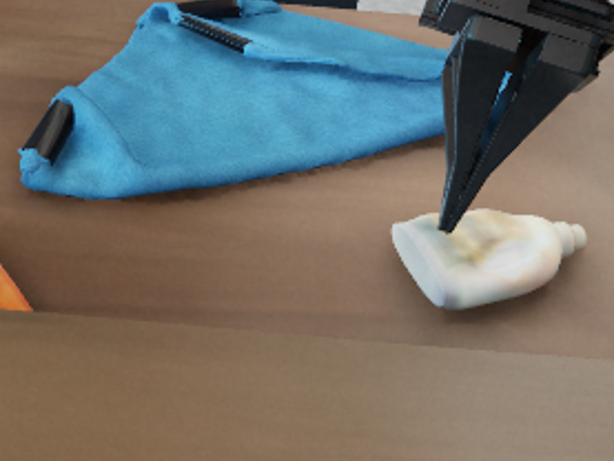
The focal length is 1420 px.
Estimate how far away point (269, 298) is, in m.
0.71
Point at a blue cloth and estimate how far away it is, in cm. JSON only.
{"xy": [289, 80], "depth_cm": 83.7}
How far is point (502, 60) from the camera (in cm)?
56.7
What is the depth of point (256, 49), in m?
0.84
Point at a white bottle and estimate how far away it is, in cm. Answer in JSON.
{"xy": [515, 247], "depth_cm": 71.9}
